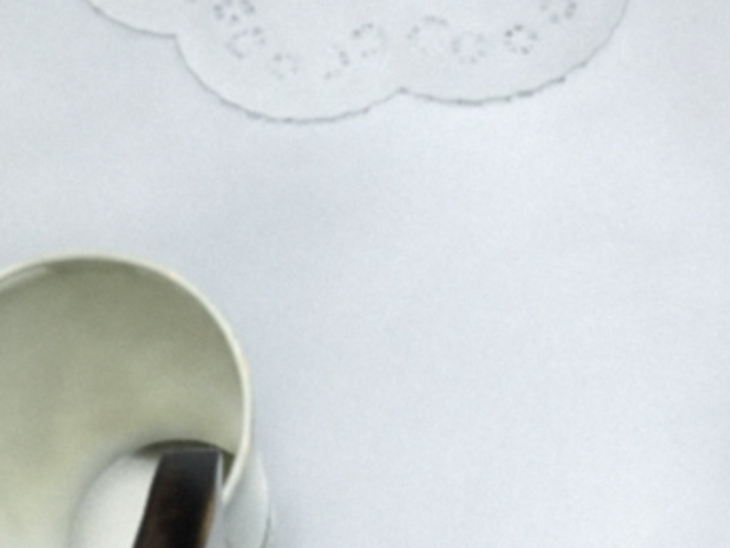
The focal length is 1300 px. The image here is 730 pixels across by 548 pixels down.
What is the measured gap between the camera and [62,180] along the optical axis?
0.45m

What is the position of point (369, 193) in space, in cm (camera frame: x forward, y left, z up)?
(43.6, -0.1, 2.6)

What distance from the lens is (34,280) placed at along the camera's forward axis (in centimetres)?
31.6

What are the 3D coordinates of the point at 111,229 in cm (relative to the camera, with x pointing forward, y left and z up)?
(44.1, 8.6, 1.5)

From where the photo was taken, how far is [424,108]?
44.8cm

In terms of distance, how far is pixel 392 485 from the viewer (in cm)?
38.9

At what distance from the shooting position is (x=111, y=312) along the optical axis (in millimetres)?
332

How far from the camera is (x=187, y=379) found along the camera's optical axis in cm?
35.7

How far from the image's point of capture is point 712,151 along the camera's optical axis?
0.43 m

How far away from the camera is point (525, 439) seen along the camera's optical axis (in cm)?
39.1

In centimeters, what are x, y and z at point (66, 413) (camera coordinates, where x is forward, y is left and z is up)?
(36.4, 8.4, -3.9)

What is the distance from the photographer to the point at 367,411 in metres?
0.40
